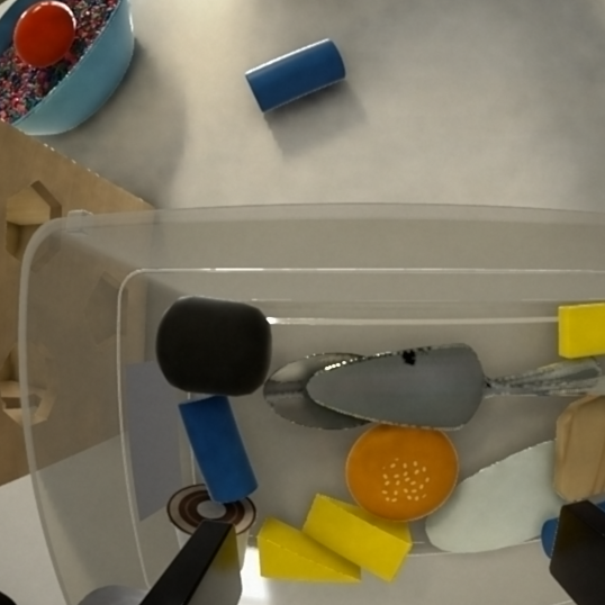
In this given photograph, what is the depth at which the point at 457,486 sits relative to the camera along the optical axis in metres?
0.194

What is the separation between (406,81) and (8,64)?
1.082 ft

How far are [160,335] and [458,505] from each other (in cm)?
18.8

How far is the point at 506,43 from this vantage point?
8.13 inches

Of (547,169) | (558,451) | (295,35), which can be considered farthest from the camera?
(295,35)

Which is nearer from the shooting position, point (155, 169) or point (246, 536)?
point (246, 536)

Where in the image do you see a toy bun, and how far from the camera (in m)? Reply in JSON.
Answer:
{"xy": [397, 476], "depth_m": 0.183}

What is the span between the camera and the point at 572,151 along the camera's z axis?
0.198 meters

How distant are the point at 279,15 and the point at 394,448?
0.982ft

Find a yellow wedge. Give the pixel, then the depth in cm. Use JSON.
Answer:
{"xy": [330, 529], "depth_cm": 19.8}

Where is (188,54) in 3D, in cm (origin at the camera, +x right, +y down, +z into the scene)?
(-9.2, -18.3, 24.2)

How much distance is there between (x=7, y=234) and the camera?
0.779 feet

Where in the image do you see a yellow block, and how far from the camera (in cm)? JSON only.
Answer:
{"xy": [599, 328], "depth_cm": 17.1}

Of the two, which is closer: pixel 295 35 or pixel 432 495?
pixel 432 495

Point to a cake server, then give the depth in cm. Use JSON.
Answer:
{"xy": [434, 393], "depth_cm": 18.6}

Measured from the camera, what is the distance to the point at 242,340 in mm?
172

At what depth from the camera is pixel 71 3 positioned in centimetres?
21.9

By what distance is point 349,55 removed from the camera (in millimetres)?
223

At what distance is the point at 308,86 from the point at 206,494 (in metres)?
0.248

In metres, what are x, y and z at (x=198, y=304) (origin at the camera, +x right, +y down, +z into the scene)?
(-0.050, 0.001, 0.182)

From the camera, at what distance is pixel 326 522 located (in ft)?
0.655
